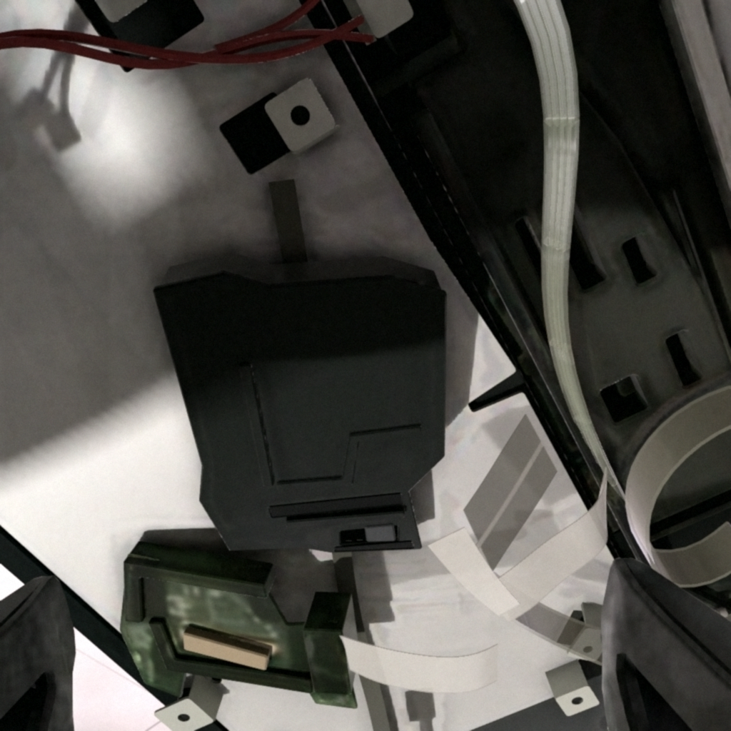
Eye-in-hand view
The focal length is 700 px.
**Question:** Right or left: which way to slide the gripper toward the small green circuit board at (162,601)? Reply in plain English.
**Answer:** The answer is left.

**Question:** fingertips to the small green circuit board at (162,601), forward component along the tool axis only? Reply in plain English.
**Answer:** The small green circuit board at (162,601) is 6.4 cm ahead.

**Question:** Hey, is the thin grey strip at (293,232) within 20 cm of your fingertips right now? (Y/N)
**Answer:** Y.

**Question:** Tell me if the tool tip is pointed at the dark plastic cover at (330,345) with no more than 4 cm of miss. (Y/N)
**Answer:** Y.

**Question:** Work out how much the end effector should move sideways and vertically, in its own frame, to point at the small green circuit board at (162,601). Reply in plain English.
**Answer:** In the tool frame, pointing the fingers straight at the small green circuit board at (162,601) calls for a shift of 4.6 cm to the left and 6.2 cm down.

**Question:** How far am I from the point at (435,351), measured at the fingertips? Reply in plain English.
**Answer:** About 5.8 cm straight-line.

